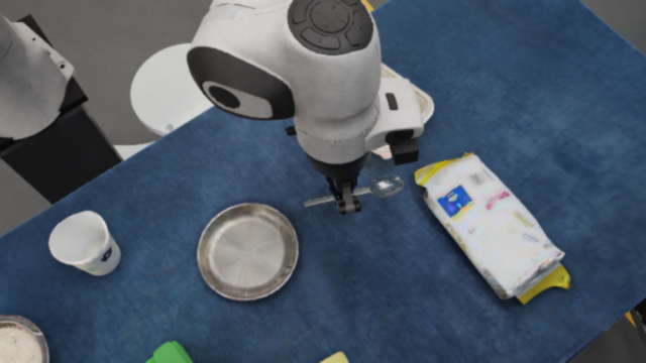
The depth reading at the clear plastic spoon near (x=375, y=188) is 82.7 cm.
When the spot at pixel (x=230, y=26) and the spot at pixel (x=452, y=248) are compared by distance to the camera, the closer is the spot at pixel (x=230, y=26).
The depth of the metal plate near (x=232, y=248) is 86.7 cm.
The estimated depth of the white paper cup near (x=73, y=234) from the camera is 83.5 cm.
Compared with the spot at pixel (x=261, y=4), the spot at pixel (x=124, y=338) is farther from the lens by 25.8 cm.
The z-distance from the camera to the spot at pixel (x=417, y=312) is 81.8 cm.
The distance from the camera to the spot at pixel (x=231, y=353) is 80.7 cm.
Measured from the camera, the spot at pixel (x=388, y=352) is 79.8 cm away.
